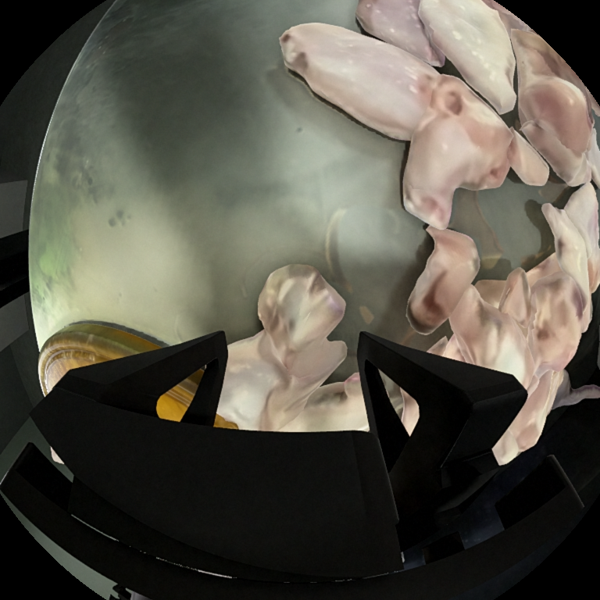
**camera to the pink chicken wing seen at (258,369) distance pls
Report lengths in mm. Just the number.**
129

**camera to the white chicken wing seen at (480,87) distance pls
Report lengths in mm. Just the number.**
57

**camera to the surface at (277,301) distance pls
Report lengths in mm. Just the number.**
111

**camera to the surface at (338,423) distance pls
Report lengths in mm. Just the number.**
125

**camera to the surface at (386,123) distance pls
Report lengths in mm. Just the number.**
81

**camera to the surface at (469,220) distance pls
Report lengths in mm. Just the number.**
108

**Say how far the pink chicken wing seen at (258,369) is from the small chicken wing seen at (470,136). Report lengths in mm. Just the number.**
150

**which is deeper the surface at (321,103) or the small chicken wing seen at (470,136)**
surface at (321,103)

